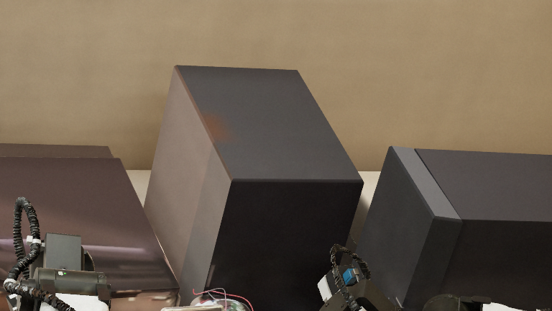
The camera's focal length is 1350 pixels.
the surface at (242,95) → the surface at (284,300) length	0.3 meters
camera depth of the surface at (52,181)	2.0 meters
depth reading for the surface at (373,163)	2.5 meters
dist the surface at (52,181) to the surface at (396,176)	0.5 meters
the surface at (242,95) distance from viewpoint	2.0 meters
range offset the surface at (533,83) behind the surface at (284,300)	0.6 meters
